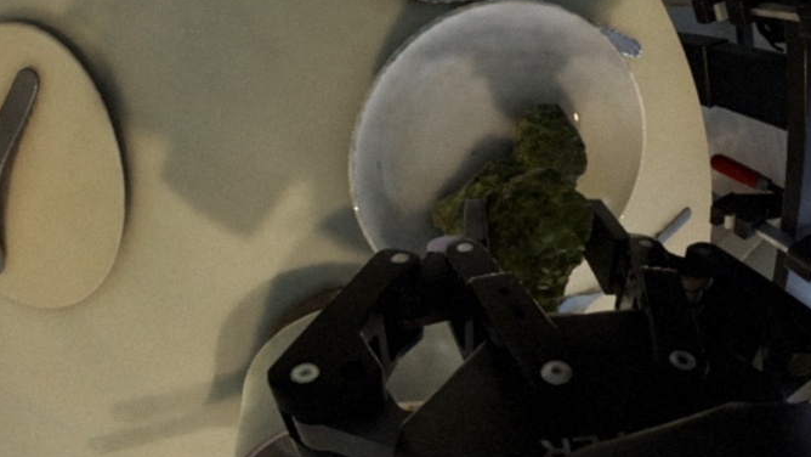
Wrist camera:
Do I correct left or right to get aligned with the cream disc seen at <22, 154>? Left
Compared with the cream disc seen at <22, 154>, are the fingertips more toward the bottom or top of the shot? Bottom
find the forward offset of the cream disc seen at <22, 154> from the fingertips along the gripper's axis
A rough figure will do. 2 cm
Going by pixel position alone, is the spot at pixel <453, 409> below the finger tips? Yes
